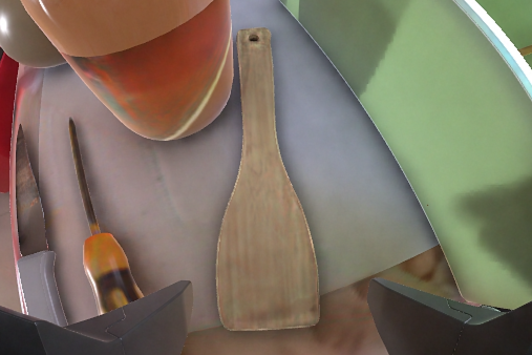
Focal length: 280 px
Q1. How far is the light wooden spatula at pixel (262, 284) from where the fingertips are, in mm?
A1. The separation between the fingertips and the light wooden spatula at pixel (262, 284) measures 43 millimeters.

Q2. Along the direction of approach, how far does pixel (142, 212) lie ahead of the tips, in mm?
A2. Counting only the direction the gripper points, pixel (142, 212) is ahead of the jaw tips by 61 millimeters.

Q3. For the fingertips, which is closer: the yellow black screwdriver at pixel (108, 256) or pixel (14, 225)?
A3. Checking the yellow black screwdriver at pixel (108, 256) against pixel (14, 225), the one nearer my gripper is the yellow black screwdriver at pixel (108, 256).

Q4. What lateral correction lines the TCP up with the knife at pixel (40, 289), in mm?
A4. Measured sideways from the fingers, the position of the knife at pixel (40, 289) is 142 millimeters to the left.

